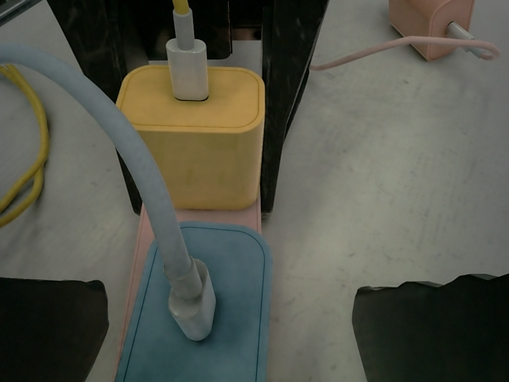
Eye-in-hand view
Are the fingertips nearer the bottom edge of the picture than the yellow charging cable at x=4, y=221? yes
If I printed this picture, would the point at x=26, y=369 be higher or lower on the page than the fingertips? lower
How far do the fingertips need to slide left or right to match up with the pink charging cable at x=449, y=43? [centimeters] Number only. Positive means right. 9.1
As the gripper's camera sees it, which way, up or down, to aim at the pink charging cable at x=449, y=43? up
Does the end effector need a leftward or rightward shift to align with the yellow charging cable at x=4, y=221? left
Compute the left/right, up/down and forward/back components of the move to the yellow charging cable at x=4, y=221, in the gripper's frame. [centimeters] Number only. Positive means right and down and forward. -9.1, 1.5, 5.3
